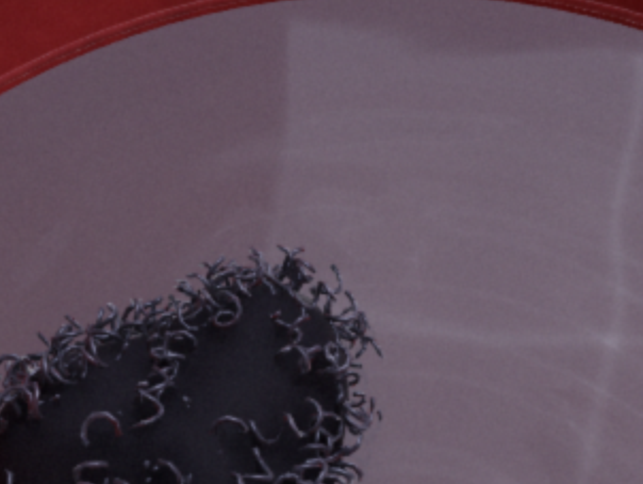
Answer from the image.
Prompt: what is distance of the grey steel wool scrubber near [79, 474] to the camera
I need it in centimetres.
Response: 17.5 centimetres

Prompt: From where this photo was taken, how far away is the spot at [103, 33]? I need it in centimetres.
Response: 24.3 centimetres

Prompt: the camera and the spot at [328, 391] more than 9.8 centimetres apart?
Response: yes

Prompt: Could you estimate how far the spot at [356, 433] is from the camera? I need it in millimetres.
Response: 197 millimetres

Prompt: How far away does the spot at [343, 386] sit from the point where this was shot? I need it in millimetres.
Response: 198 millimetres

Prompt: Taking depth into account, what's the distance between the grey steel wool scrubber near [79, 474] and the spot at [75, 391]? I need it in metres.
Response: 0.014 metres

